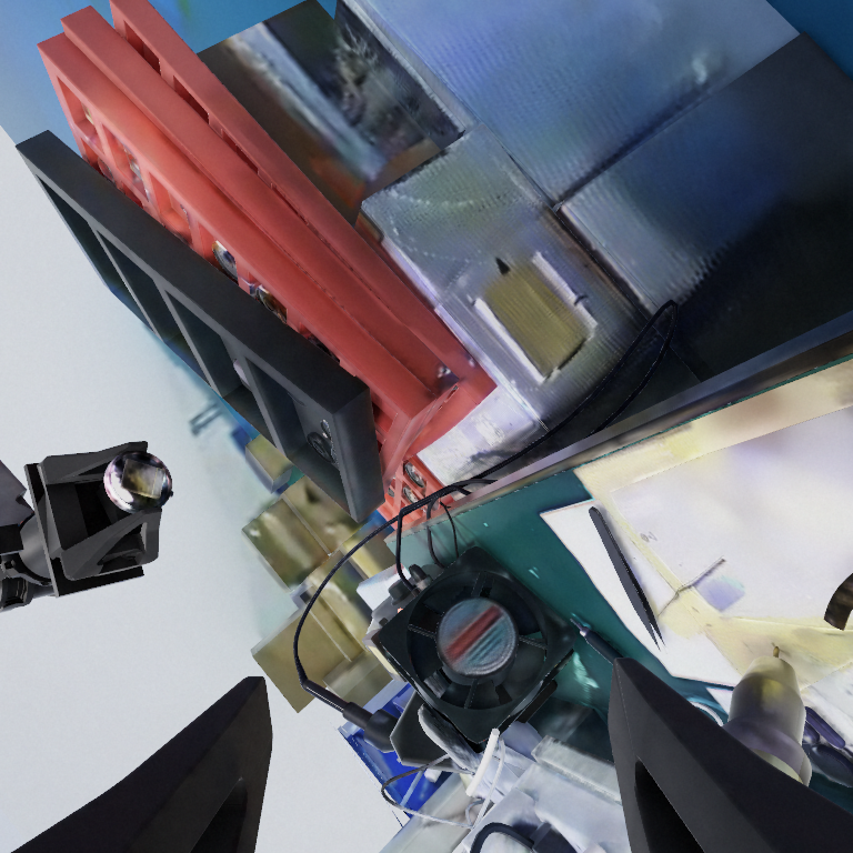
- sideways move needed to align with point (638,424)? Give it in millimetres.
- 96 mm right
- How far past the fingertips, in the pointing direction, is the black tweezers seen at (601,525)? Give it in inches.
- 10.2 in
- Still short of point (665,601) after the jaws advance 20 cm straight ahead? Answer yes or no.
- yes
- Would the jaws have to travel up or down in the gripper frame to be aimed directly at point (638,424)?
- down
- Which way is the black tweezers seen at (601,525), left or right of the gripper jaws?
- right
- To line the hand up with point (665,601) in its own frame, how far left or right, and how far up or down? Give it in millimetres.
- 135 mm right, 165 mm down
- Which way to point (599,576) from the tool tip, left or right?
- right
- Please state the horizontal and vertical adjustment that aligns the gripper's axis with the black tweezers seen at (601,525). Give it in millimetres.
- 95 mm right, 118 mm down
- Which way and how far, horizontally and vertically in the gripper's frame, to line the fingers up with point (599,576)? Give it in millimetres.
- 107 mm right, 180 mm down
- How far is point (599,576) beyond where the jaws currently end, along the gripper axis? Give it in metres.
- 0.299 m
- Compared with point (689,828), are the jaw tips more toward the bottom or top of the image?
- top
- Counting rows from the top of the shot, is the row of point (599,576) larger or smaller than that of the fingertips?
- smaller
